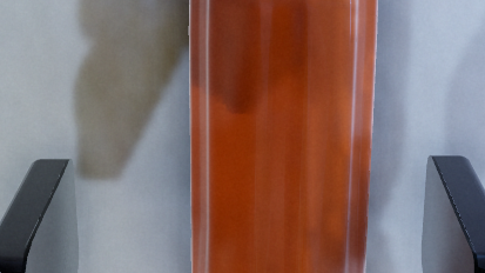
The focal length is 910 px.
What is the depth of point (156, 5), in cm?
15.9
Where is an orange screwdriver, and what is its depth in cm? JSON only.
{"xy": [273, 228], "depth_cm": 13.9}
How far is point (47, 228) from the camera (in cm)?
13.5
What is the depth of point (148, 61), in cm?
16.2
